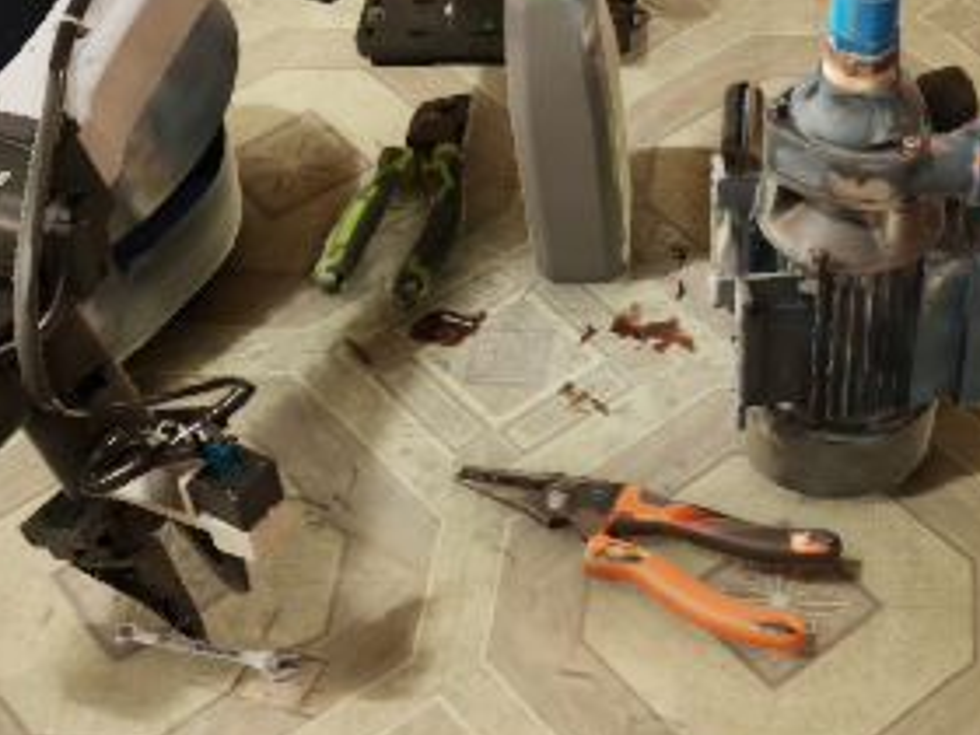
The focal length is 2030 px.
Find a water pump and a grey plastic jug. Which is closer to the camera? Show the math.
Water pump: at (820, 246), depth ≈ 103.5 cm
Grey plastic jug: at (568, 29), depth ≈ 114.2 cm
Compare the depths: 103.5 < 114.2
Closer: water pump
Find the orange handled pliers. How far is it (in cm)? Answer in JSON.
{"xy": [635, 516], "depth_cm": 112.7}
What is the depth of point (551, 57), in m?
1.151
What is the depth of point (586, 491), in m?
1.148
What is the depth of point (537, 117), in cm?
118.0
